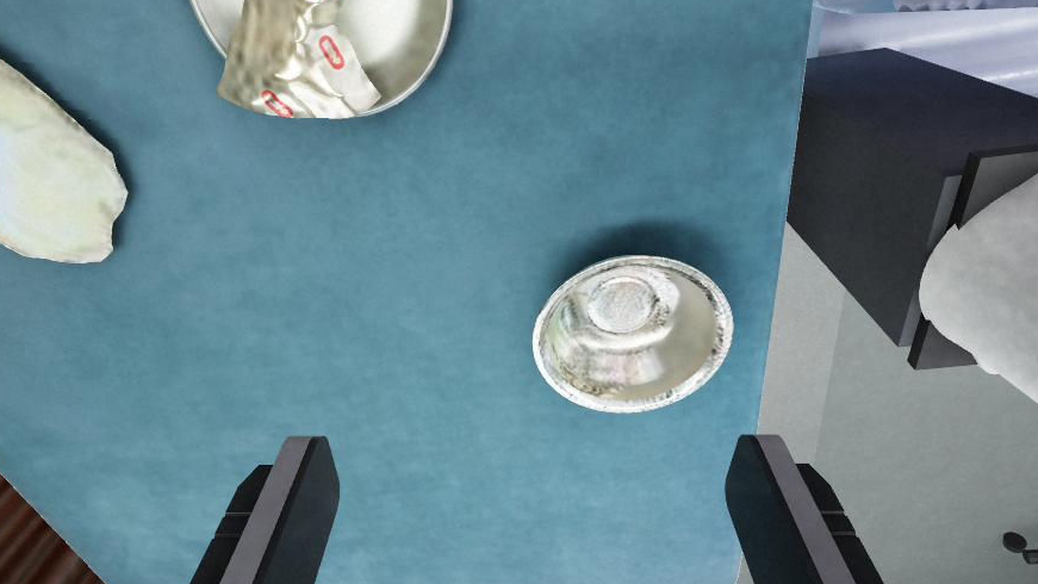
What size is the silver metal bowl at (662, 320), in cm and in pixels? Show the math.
Physical size ≈ 13.0 cm
Opposite edges: (532, 334), (732, 334)
Size in pixels = 732 - 532 = 200 px
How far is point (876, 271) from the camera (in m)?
0.439
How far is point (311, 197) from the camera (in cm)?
35.7
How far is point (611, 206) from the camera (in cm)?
35.9
